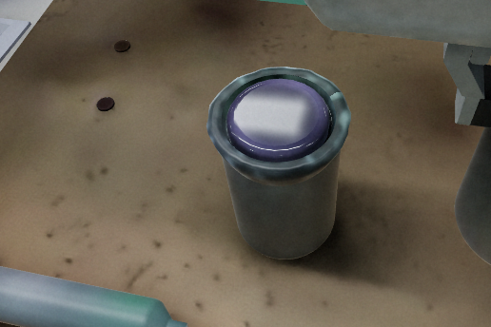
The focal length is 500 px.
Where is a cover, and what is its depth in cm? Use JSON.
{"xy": [288, 118], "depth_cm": 22.7}
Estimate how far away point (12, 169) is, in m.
0.337
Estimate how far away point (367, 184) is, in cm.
32.0
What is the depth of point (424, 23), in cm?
14.4
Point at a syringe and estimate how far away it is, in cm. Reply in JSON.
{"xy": [120, 318], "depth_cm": 24.5}
